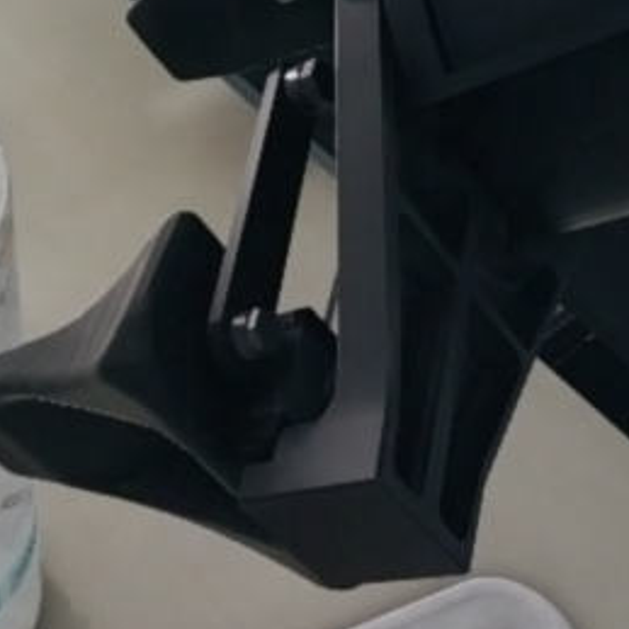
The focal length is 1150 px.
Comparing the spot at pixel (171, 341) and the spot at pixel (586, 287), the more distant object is the spot at pixel (586, 287).
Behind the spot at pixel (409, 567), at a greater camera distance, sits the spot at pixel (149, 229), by 44cm.
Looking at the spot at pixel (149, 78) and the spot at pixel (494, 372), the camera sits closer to the spot at pixel (494, 372).
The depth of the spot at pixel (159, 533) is 48cm.
